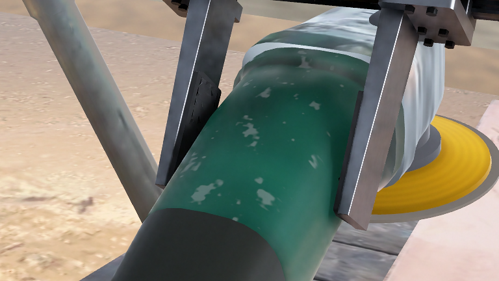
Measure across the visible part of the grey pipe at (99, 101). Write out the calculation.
Actual size ≈ 3.4 cm
Endpoints: (83, 110), (120, 91)
Size in pixels = √((120 − 83)² + (110 − 91)²) = 42 px
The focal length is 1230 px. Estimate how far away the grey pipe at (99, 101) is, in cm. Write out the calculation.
Distance from the camera = focal length × actual size ÷ size in pixels = 1230 × 3.4 ÷ 42 = 99.6 cm
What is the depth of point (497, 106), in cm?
89.1
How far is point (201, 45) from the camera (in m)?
0.456
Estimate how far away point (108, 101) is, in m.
0.997
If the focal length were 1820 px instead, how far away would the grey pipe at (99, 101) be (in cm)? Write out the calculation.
Distance from the camera = focal length × actual size ÷ size in pixels = 1820 × 3.4 ÷ 42 = 147.3 cm
